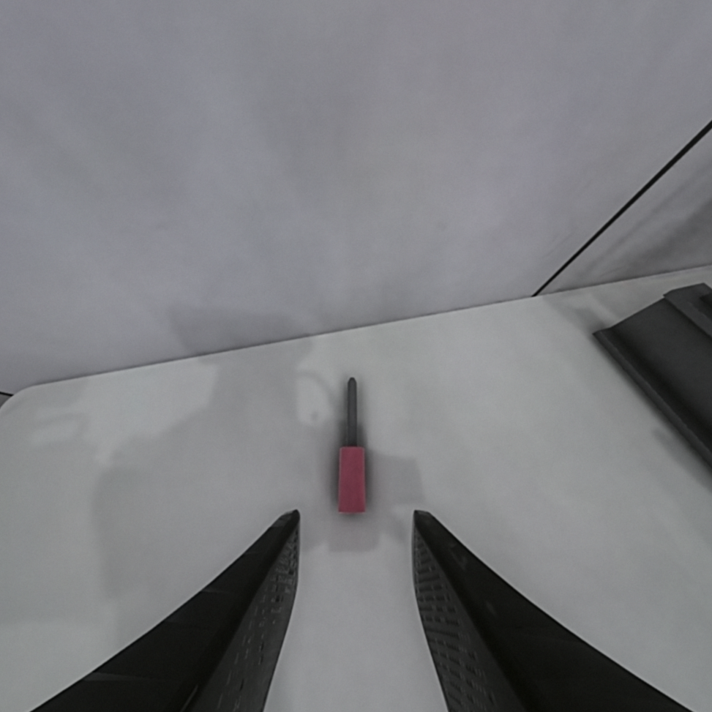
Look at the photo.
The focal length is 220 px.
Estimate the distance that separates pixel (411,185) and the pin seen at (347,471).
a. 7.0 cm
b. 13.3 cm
b
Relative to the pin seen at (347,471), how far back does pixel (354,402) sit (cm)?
2.3 cm.
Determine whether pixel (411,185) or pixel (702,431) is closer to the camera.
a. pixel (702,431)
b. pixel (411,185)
b
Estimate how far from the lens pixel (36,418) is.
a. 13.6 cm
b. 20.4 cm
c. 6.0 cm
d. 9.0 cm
a
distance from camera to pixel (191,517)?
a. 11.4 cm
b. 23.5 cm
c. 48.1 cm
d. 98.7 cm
a
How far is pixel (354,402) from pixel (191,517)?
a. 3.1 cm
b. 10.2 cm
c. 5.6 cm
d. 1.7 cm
b
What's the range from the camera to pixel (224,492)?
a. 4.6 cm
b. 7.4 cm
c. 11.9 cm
c
